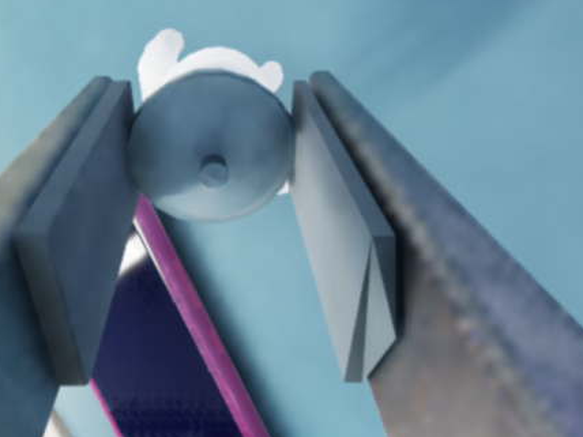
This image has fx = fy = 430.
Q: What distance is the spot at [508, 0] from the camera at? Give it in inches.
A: I'd estimate 4.5 inches.
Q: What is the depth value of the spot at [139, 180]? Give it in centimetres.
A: The spot at [139, 180] sits about 7.0 centimetres away.
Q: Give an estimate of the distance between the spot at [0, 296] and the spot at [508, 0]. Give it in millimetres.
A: Close to 129 millimetres.
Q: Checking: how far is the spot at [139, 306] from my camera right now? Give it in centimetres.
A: Depth: 17.8 centimetres.
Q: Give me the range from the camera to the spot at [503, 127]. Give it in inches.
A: The camera is 5.0 inches from the spot at [503, 127].
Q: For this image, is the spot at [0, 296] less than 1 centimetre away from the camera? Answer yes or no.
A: no
